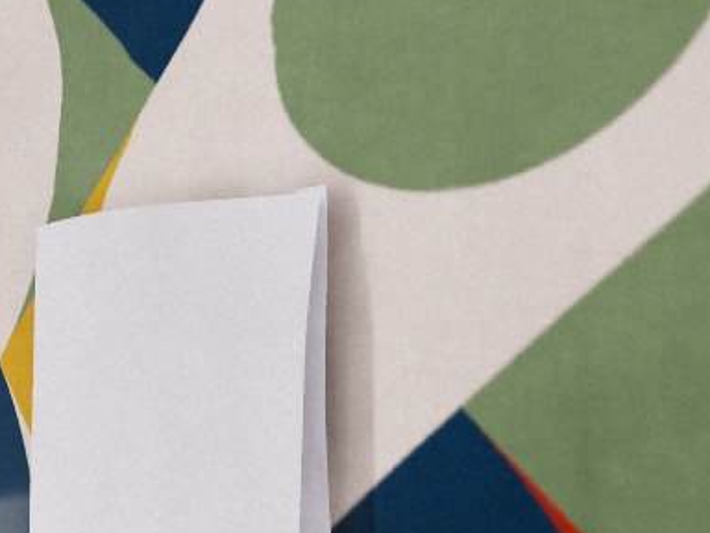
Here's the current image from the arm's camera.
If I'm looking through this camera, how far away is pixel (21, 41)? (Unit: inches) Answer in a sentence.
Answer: The range from the camera to pixel (21, 41) is 11.2in.
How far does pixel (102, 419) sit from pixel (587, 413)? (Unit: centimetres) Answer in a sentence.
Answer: The direct distance between pixel (587, 413) and pixel (102, 419) works out to 14.6cm.
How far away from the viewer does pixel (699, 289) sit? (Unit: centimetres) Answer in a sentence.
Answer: Pixel (699, 289) is at a depth of 14.2cm.
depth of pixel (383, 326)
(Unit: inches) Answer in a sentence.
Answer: The distance between the lens and pixel (383, 326) is 6.9in.
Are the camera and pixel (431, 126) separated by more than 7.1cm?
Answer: Yes.
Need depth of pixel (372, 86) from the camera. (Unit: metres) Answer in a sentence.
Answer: Pixel (372, 86) is at a depth of 0.183m.
